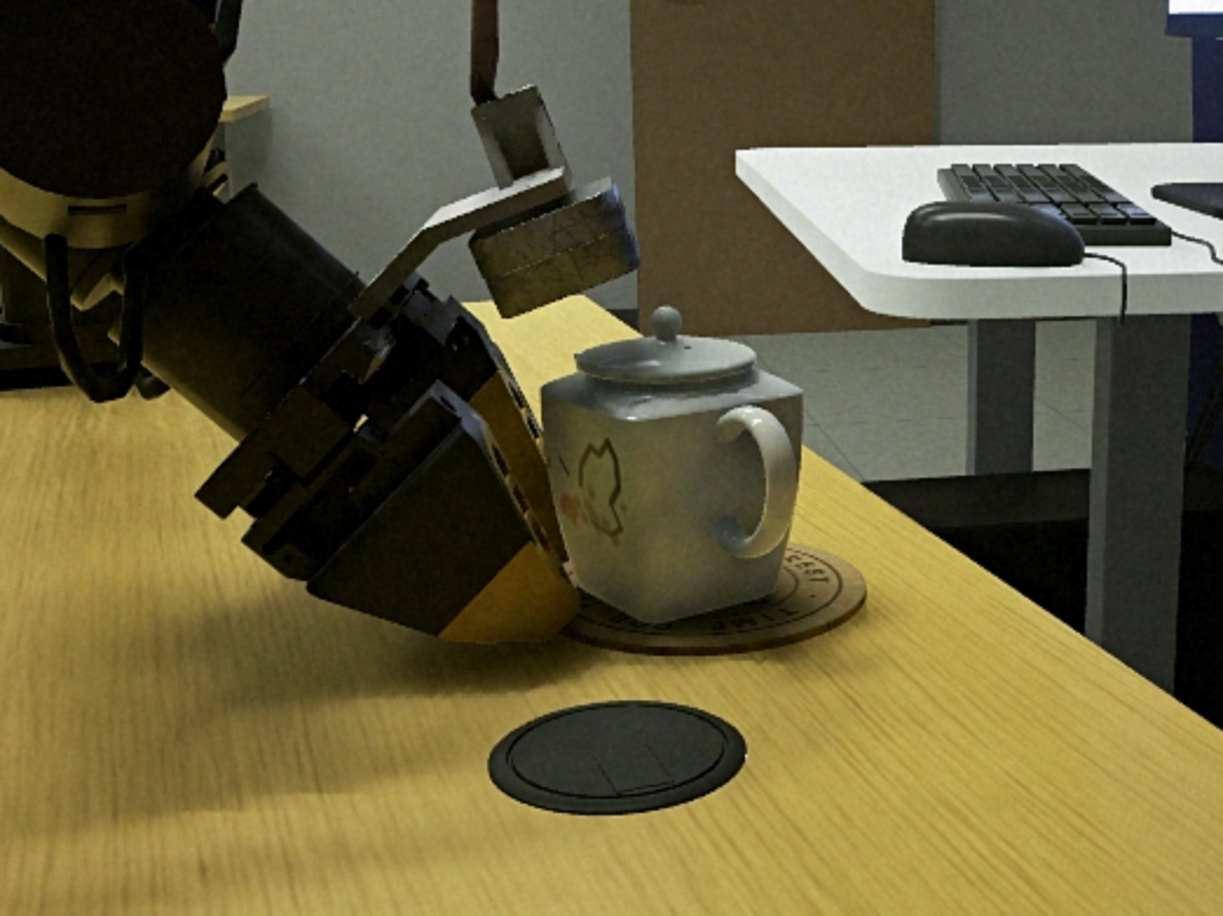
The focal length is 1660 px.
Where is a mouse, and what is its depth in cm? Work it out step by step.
Position in the image: (1025, 223)
Opposite edges: (902, 234), (1080, 234)
Size in pixels = 1080 - 902 = 178 px
True size ≈ 10.9 cm
Distance from the camera = focal length · true size / size in pixels = 1660 · 10.9 / 178 = 101.7 cm
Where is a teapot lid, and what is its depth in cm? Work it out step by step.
Position in the image: (673, 364)
Opposite edges: (598, 344), (744, 344)
Size in pixels = 744 - 598 = 146 px
True size ≈ 4.3 cm
Distance from the camera = focal length · true size / size in pixels = 1660 · 4.3 / 146 = 48.9 cm
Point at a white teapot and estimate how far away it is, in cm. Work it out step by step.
Position in the image: (664, 490)
Opposite edges: (668, 620), (671, 382)
Size in pixels = √((671 - 668)² + (620 - 382)²) = 238 px
True size ≈ 6.8 cm
Distance from the camera = focal length · true size / size in pixels = 1660 · 6.8 / 238 = 47.4 cm
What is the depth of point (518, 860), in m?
0.346
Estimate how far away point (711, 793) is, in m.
0.376
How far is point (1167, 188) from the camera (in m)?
1.370
